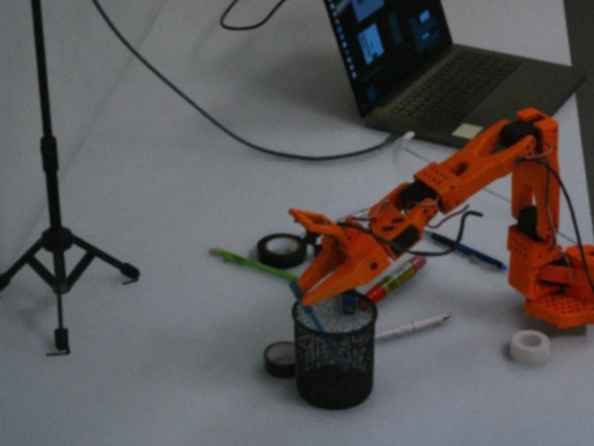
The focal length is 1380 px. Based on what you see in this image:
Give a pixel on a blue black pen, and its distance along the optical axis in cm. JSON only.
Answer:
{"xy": [479, 256], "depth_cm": 175.5}

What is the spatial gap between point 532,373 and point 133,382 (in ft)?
1.458

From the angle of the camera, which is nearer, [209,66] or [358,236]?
[358,236]

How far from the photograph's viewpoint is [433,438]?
1.447m

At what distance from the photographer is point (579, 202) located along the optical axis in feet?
6.229

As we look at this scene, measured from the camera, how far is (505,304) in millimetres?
1673

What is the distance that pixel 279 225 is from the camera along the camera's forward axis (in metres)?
1.845

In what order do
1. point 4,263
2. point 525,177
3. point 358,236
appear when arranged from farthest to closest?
point 4,263 > point 525,177 > point 358,236

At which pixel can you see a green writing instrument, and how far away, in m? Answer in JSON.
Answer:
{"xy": [249, 262], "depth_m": 1.747}

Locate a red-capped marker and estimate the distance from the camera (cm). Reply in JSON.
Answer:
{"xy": [405, 268], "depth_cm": 170.6}

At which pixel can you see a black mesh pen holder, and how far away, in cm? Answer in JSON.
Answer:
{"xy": [339, 393], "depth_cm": 147.5}

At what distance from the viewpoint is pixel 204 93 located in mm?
2223

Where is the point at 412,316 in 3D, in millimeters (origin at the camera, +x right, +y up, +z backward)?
(138, -112, -1649)

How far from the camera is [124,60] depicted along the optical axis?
7.495 feet

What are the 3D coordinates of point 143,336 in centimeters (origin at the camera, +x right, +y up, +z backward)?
(-17.9, -13.2, -161.6)

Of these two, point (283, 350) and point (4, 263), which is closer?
point (283, 350)

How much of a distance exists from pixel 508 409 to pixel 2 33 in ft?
2.445

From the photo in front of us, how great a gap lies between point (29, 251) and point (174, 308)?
0.184 meters

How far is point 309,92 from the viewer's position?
2.226 metres

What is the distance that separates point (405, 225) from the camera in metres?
1.429

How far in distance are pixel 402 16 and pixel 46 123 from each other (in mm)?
840
